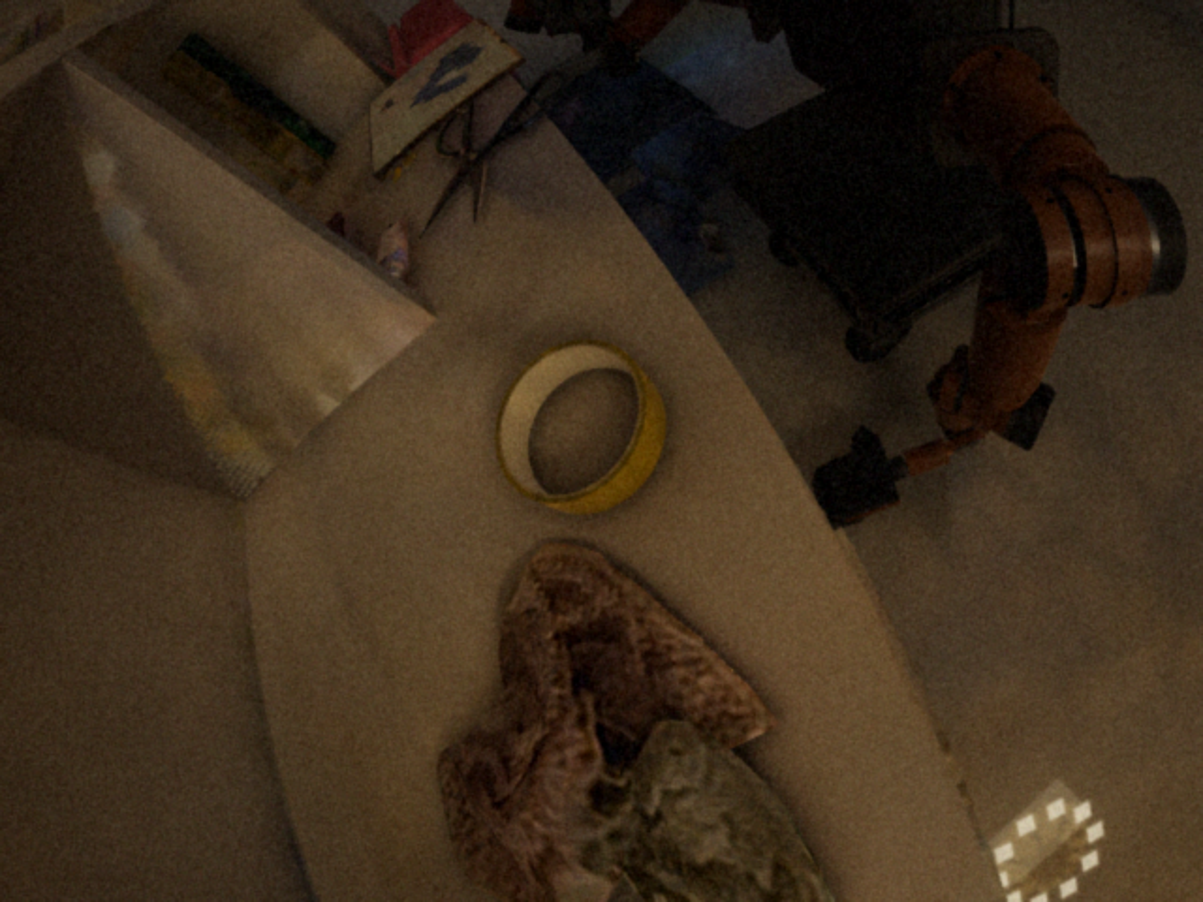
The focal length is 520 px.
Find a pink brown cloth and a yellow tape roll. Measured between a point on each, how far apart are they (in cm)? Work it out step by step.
Pink brown cloth: at (504, 833), depth ≈ 17.2 cm
Yellow tape roll: at (557, 371), depth ≈ 26.7 cm
Offset in the image plane ≈ 19.8 cm
Depth offset = 26.7 − 17.2 = 9.5 cm
Distance = √(offset in the image plane² + depth offset²) = √(19.8² + 9.5²) = 22.0 cm
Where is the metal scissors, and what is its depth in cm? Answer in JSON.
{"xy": [480, 166], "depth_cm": 38.3}
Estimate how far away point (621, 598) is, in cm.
21.7
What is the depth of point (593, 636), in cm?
21.3
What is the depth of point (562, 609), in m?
0.225
